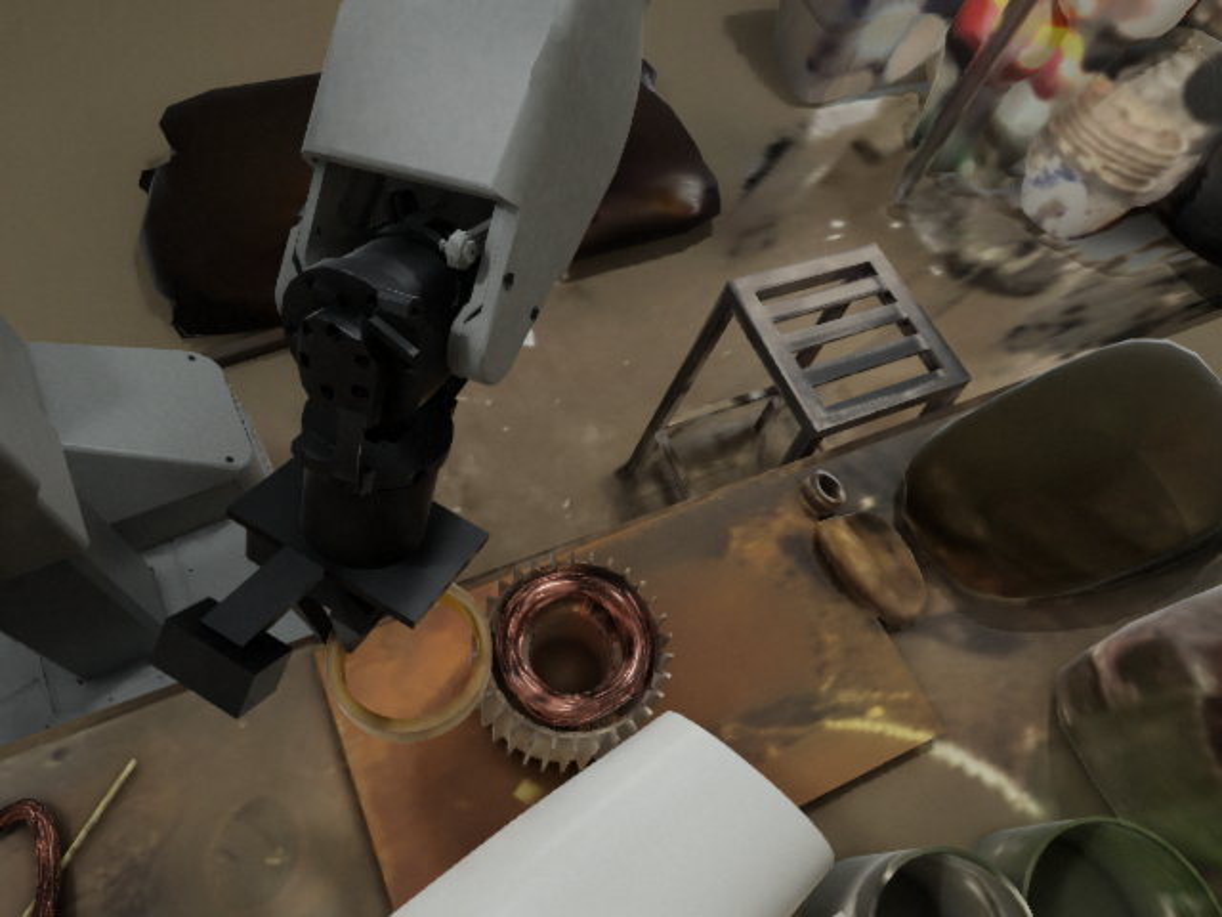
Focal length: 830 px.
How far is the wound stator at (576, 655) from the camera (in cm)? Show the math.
Physical size ~ 12.7 cm
Edge pixels: (567, 763), (584, 561)
Apparent size = sqrt((584 - 567)**2 + (763 - 561)**2) = 203 px
Depth = focal length * physical size / apparent size = 830 * 12.7 / 203 = 51.9 cm
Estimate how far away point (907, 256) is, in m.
2.038
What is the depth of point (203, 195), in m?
1.638
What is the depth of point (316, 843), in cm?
53.8
